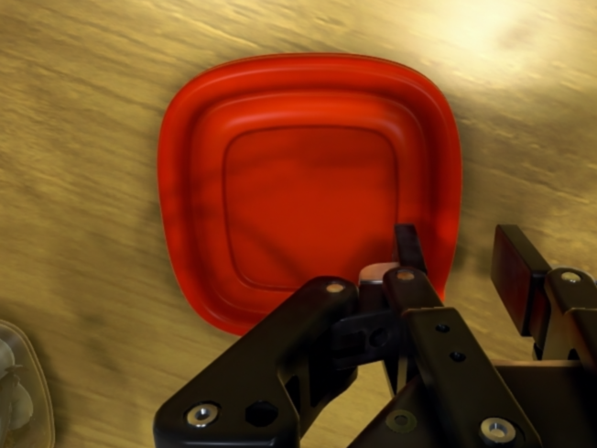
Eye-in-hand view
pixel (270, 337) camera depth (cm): 10.1
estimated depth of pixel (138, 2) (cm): 17.1
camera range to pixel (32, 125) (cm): 19.1
